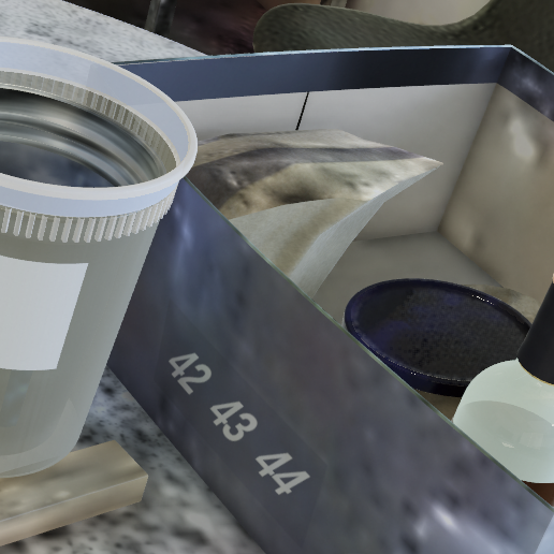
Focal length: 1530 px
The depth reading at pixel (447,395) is 25.1 inches.
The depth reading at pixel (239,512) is 24.6 inches.
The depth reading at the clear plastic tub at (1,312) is 21.0 inches.
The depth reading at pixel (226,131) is 29.6 inches.
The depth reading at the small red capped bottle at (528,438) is 21.7 inches.
